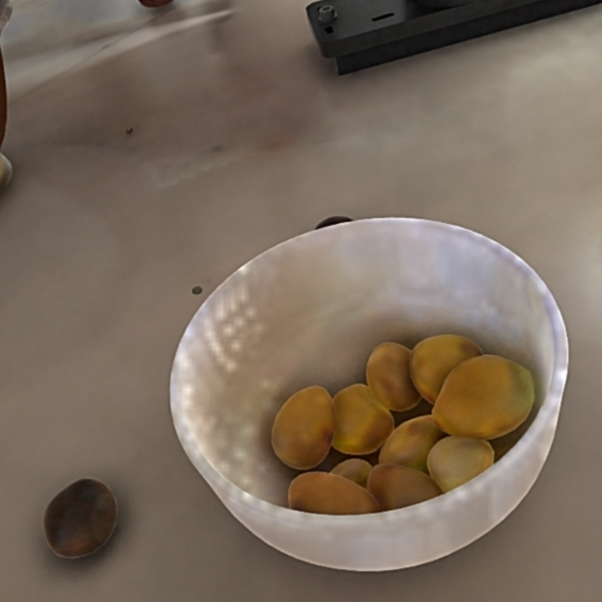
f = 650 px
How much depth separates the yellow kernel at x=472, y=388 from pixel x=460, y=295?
3.1cm.
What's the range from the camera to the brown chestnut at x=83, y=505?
22.6cm.
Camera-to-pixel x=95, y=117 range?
48.6cm.
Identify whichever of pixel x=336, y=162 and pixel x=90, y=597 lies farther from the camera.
Pixel x=336, y=162.
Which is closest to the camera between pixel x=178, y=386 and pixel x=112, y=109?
Pixel x=178, y=386.
